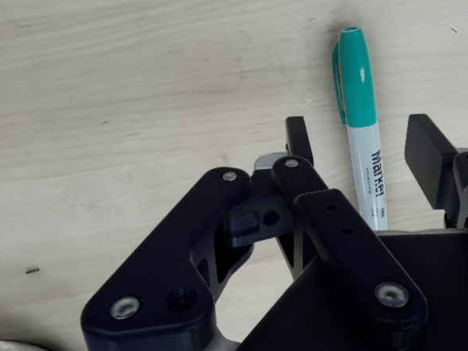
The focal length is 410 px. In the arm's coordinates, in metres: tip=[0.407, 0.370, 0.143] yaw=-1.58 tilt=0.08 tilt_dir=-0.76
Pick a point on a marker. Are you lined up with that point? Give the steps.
Marker: at (369, 177)
Where the gripper would land: (328, 91)
Error right in the picture ≈ 0.020 m
Error up in the picture ≈ -0.044 m
Picture right, in the arm's axes = (cos(yaw), sin(yaw)) = (cos(-1.58), sin(-1.58)) = (-0.009, -1.000)
Picture up, in the arm's axes = (-sin(yaw), cos(yaw)) = (1.000, -0.009)
Move = error right * picture right + error up * picture up = 0.020 * (-0.009, -1.000) + (-0.044) * (1.000, -0.009) = (-0.044, -0.020) m
Target = tip + move = (0.407, 0.370) + (-0.044, -0.020) = (0.363, 0.350) m
Distance to move = sqrt((-0.044)^2 + (-0.020)^2) = 0.048 m
Lined up (within 0.02 m)? 0.048 >= 0.02, so no
